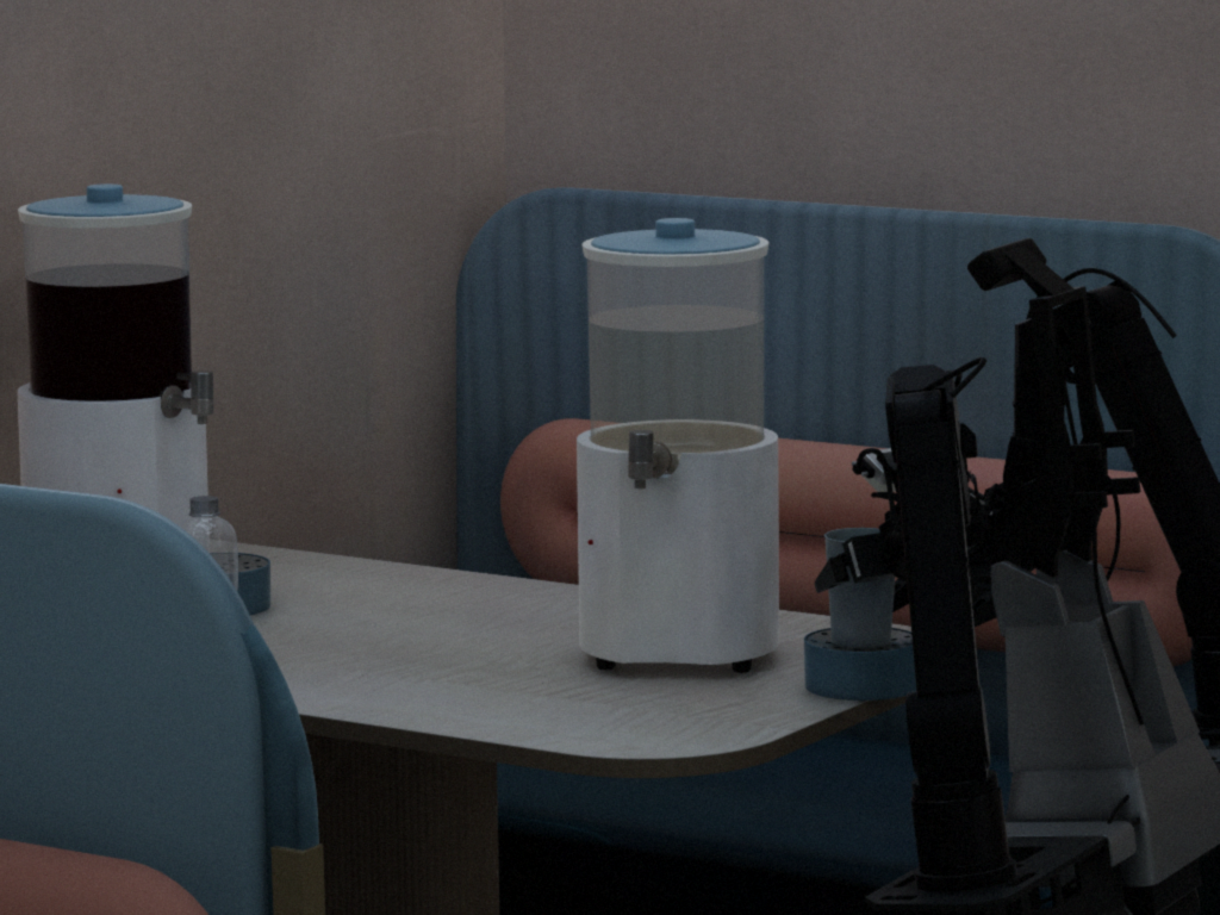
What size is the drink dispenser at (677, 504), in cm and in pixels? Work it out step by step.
True span: about 40.8 cm
Endpoints: (674, 266), (680, 663)
Apparent span = sqrt((680 - 674)^2 + (663 - 266)^2) = 397 px
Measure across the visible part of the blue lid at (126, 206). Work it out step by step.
True span: about 18.5 cm
Endpoints: (23, 206), (191, 206)
Apparent span = 191 - 23 = 168 px
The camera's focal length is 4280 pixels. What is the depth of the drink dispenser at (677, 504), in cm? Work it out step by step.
Depth = focal length * true span / apparent span = 4280 * 40.8 / 397 = 439.9 cm
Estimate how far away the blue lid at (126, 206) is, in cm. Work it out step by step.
Depth = focal length * true span / apparent span = 4280 * 18.5 / 168 = 471.3 cm
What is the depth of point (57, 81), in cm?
492.4
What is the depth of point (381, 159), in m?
5.478
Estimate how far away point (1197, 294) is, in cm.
508.3
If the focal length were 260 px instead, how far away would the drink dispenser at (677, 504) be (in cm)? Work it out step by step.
Depth = focal length * true span / apparent span = 260 * 40.8 / 397 = 26.7 cm
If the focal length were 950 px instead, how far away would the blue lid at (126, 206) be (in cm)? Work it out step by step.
Depth = focal length * true span / apparent span = 950 * 18.5 / 168 = 104.6 cm
